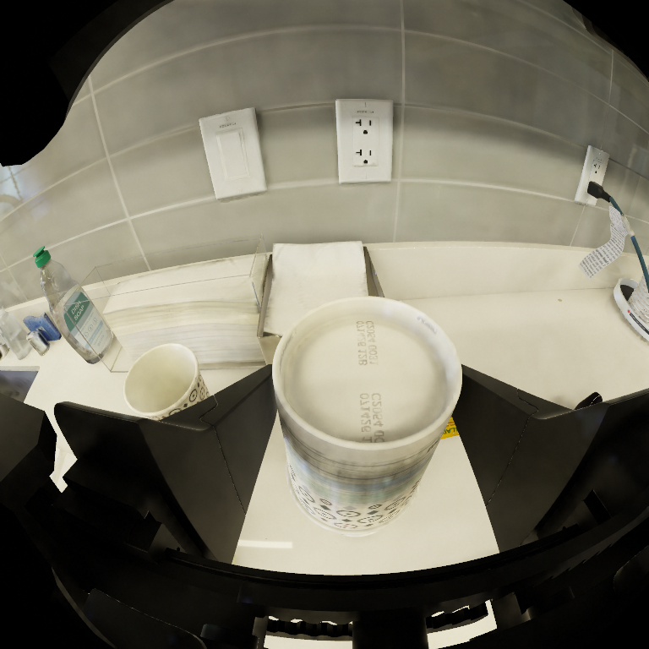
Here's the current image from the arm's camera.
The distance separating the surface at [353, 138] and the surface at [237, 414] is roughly 34.5 centimeters.
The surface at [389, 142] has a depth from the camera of 30.4 centimeters.
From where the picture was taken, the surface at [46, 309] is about 41.9 centimeters away.
